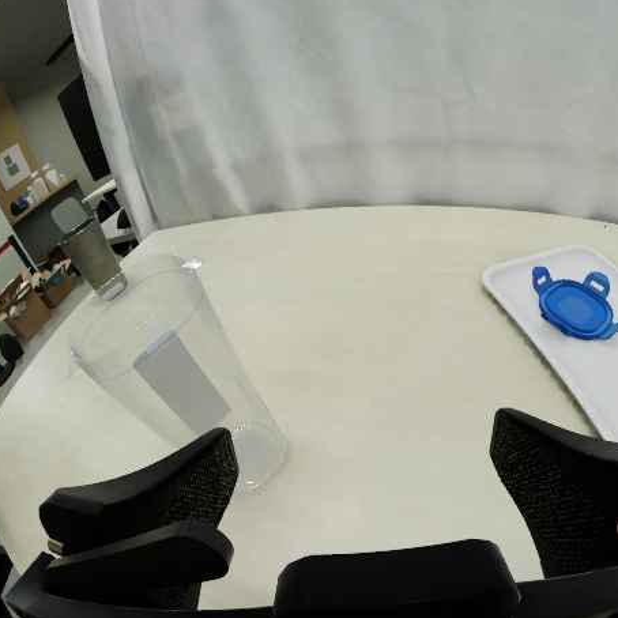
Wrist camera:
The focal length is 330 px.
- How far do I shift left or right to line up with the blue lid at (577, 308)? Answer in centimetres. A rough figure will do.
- 24 cm right
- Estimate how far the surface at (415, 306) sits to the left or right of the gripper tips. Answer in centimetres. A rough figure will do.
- 7 cm right
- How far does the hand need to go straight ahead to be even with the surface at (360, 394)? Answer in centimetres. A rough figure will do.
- 16 cm
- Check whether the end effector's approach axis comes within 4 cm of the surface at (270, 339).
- no
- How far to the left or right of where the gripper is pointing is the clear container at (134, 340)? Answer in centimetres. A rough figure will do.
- 9 cm left
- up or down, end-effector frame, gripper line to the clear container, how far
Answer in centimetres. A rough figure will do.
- 4 cm up
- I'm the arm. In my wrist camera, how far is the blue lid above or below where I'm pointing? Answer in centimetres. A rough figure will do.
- 3 cm up
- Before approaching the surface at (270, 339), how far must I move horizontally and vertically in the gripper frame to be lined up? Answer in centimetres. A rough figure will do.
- 8 cm left and 2 cm down
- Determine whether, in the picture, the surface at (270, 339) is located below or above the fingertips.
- above
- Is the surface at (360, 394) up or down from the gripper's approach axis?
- down
